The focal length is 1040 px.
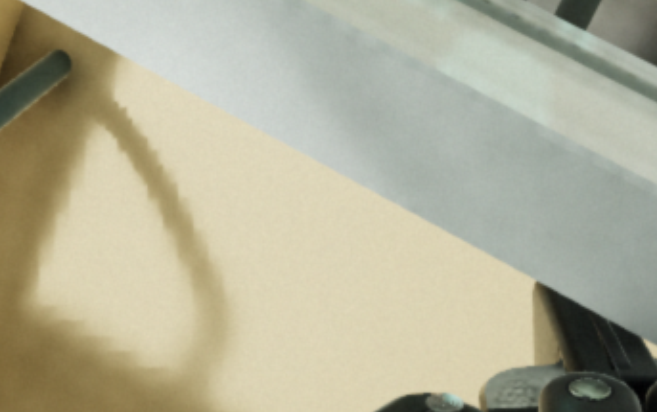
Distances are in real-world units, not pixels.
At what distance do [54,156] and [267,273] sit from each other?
0.251 ft

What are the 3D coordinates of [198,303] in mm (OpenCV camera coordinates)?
(-40, 30, 326)

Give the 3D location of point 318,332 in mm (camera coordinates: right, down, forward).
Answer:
(-3, 38, 316)

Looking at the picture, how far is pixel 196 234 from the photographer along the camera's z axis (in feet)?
1.052

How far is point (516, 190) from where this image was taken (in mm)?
138

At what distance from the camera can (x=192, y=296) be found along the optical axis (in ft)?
1.068

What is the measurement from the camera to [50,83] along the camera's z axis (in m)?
0.308

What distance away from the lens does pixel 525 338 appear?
29.8cm

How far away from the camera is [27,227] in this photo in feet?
1.107

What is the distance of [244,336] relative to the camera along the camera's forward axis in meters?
0.324

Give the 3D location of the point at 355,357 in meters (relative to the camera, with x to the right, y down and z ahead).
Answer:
(0.008, 0.045, 0.314)

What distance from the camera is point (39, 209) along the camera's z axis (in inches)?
13.18

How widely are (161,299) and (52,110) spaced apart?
68 millimetres

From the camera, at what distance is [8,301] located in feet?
1.133
